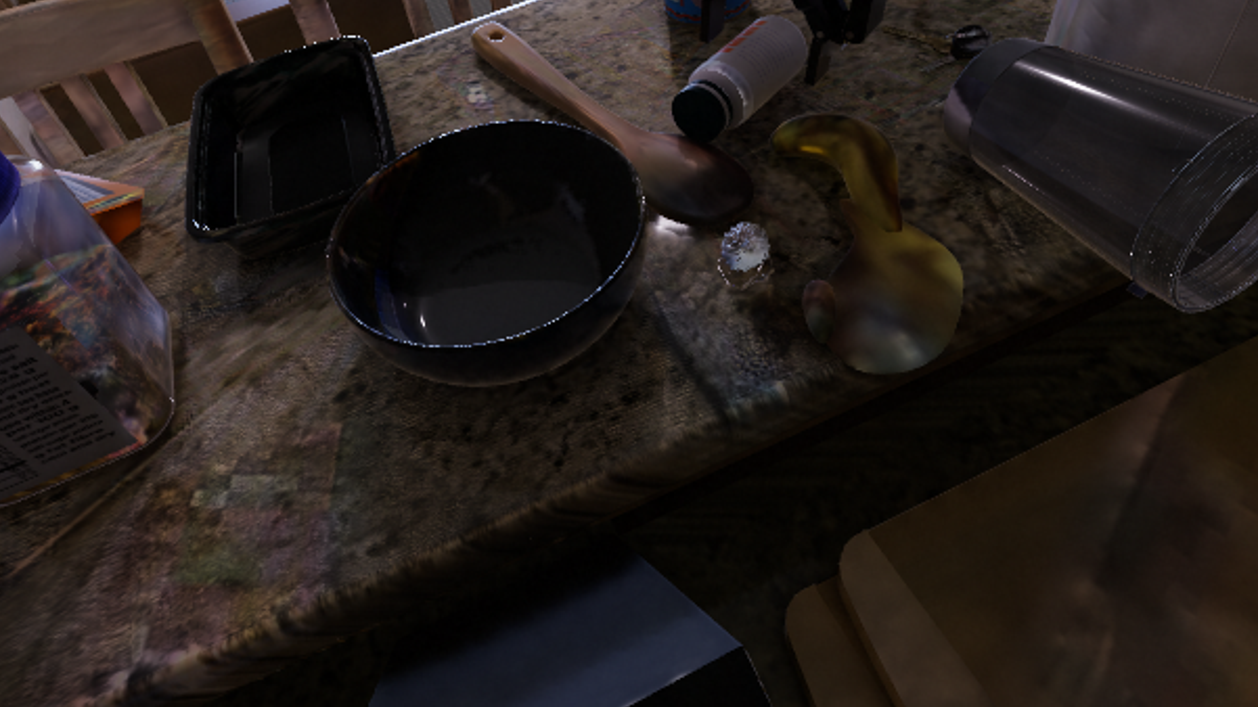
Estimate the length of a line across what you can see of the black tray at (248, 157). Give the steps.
Real span ≈ 14.9 cm
Edge pixels: (186, 176), (391, 125)
Span in pixels = √((391 − 186)² + (176 − 125)²) = 211 px
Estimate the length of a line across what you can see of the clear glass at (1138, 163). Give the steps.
Real span ≈ 9.7 cm
Edge pixels: (1113, 267), (1160, 75)
Span in pixels = √((1160 − 1113)² + (267 − 75)²) = 198 px
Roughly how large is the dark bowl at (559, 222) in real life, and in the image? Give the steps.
Real span ≈ 17.9 cm
Edge pixels: (327, 254), (646, 254)
Span in pixels = 646 − 327 = 319 px
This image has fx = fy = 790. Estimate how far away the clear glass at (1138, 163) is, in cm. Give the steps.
Distance = focal length × real span / span in pixels = 790 × 9.7 / 198 = 38.7 cm
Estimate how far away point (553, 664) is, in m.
0.293
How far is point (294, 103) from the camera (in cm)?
68.1
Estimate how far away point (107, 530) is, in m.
0.420
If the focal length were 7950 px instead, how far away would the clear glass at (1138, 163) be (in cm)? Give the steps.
Distance = focal length × real span / span in pixels = 7950 × 9.7 / 198 = 389.5 cm
